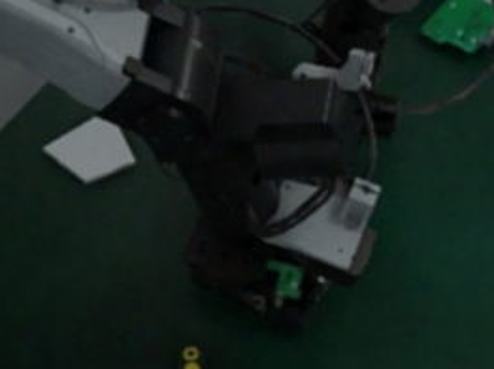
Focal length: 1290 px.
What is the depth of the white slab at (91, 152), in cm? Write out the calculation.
Real size ≈ 5.6 cm
Endpoints: (64, 166), (122, 137)
Size in the image = sqrt((122 - 64)^2 + (166 - 137)^2) = 65 px
Distance = focal length * real size / size in the image = 1290 * 5.6 / 65 = 111.1 cm
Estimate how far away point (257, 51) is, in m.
1.190
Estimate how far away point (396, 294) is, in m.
1.080
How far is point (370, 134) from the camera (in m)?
0.985
